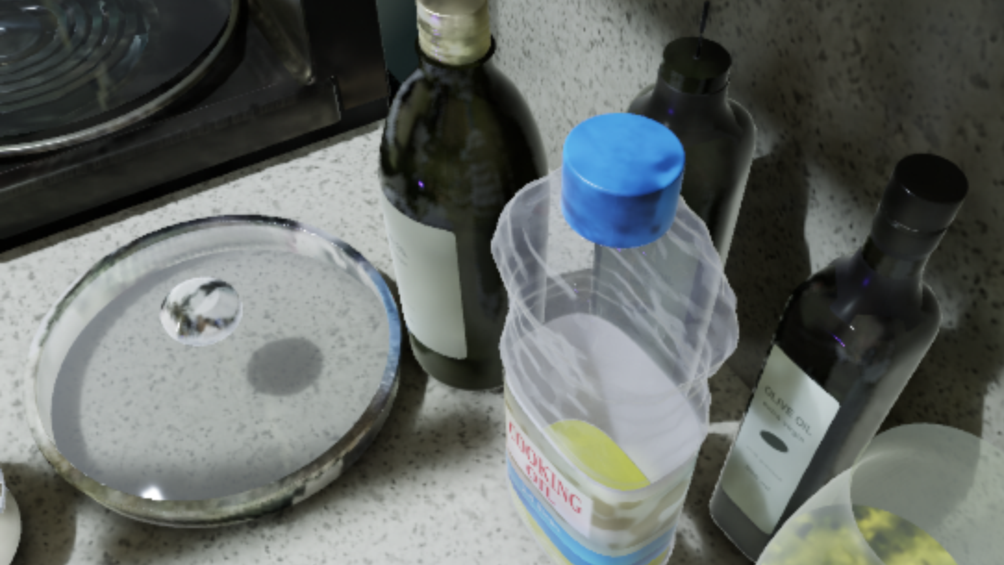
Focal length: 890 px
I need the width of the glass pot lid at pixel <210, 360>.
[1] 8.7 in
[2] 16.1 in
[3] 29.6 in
1

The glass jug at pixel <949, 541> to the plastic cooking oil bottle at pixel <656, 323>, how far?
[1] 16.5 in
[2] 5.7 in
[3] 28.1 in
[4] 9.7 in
2

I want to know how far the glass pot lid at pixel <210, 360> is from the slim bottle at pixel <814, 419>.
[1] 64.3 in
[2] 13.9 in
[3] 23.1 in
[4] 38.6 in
2

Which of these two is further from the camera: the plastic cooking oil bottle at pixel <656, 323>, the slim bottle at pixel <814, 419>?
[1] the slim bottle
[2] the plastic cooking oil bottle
1

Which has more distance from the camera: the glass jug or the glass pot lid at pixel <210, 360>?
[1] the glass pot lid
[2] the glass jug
1

